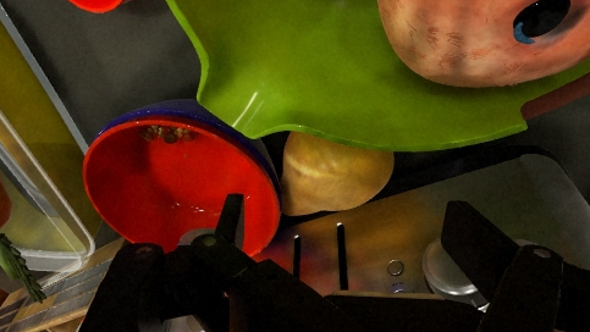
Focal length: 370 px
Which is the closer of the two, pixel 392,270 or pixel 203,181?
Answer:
Pixel 392,270 is closer.
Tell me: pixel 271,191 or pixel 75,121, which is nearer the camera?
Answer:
The nearer one is pixel 271,191.
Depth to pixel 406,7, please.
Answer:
That's 134 mm.
